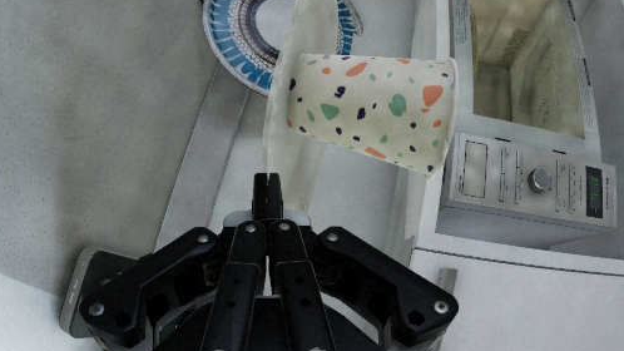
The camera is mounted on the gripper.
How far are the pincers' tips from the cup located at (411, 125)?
0.10 metres
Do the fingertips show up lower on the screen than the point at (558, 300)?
no
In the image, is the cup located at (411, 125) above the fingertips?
yes
